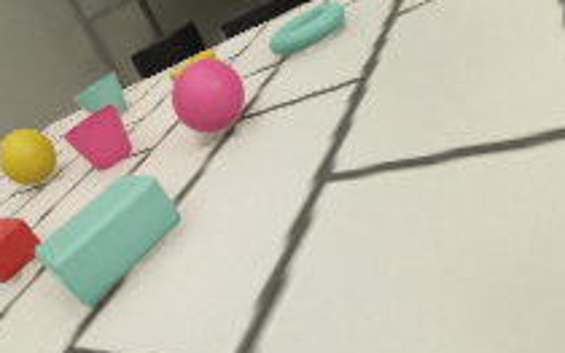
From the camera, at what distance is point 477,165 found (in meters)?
0.127

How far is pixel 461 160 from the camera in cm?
13.2

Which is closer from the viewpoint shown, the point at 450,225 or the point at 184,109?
the point at 450,225

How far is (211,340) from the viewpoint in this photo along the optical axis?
0.353 ft

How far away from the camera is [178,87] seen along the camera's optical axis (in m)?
0.215

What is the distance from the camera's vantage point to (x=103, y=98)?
40.6cm

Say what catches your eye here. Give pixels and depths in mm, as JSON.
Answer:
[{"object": "pink toy", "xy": [100, 130], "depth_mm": 264}]

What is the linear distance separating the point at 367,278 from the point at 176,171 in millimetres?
137

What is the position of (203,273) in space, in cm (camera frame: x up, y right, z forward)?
(-3.1, -2.7, 13.3)

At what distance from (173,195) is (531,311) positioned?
0.141 metres

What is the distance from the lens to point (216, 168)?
0.198 metres

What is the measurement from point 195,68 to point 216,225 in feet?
0.314

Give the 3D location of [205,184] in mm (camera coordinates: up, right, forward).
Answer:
(-4, -38, 189)

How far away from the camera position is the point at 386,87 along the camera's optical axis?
0.629ft

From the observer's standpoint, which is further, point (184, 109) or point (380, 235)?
point (184, 109)

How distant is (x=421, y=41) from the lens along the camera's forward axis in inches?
8.52
